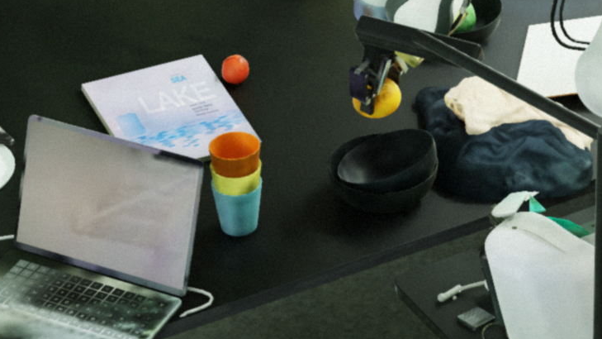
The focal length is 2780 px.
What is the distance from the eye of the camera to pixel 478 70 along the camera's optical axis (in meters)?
3.553

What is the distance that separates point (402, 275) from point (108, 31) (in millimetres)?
941

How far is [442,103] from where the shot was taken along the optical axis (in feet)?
14.626

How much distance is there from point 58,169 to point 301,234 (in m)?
0.385

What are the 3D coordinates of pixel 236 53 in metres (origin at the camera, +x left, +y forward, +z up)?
(0.109, 4.677, 0.196)

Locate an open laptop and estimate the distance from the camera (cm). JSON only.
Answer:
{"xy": [89, 187], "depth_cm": 413.3}

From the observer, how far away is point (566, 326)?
148.56 inches

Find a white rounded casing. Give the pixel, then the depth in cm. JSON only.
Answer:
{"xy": [547, 276], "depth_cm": 375.3}

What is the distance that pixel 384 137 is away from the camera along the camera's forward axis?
4335 millimetres

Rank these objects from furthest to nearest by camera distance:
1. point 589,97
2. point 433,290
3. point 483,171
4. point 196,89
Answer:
point 196,89
point 483,171
point 433,290
point 589,97

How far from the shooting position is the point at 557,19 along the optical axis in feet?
15.499

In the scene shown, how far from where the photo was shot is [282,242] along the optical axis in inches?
165.82

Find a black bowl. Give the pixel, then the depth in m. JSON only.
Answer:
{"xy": [384, 160], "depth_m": 4.338}

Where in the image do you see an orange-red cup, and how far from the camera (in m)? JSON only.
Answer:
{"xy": [242, 153], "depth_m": 4.212}

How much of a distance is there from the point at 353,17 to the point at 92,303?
90.7 centimetres

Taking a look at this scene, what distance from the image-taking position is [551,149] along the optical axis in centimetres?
429.3

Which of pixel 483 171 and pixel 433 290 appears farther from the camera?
pixel 483 171

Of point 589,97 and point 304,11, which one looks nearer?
point 589,97

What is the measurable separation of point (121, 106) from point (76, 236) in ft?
1.395

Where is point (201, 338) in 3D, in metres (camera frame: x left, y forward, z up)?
(0.186, 5.226, -0.318)

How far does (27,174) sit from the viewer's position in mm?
4180
